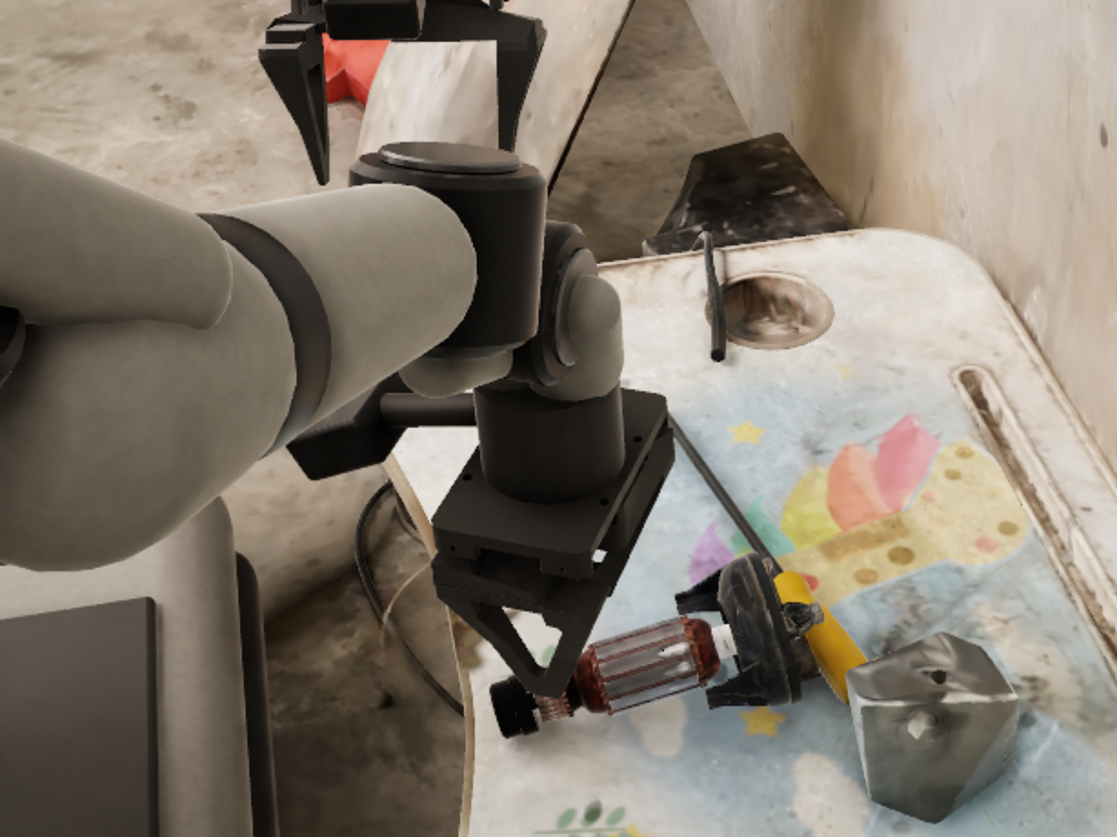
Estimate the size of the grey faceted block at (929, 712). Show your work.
Physical span ≈ 7.6 cm
Opposite edges: (902, 647), (967, 802)
Span in the image = √((967 - 902)² + (802 - 647)²) = 168 px
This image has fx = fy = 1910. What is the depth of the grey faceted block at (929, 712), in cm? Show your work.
Distance = focal length · physical span / span in the image = 1910 · 7.6 / 168 = 86.4 cm
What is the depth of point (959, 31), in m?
1.207
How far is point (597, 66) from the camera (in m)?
1.336
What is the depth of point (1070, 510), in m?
1.019
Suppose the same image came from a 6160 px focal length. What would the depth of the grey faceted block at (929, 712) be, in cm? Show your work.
Distance = focal length · physical span / span in the image = 6160 · 7.6 / 168 = 278.7 cm
